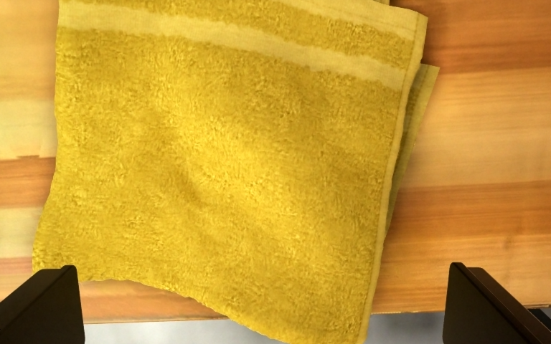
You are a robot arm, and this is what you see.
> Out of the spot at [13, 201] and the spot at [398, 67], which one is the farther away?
spot at [13, 201]
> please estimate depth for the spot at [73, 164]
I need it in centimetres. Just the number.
21.2
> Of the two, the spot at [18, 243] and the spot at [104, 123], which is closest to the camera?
spot at [104, 123]
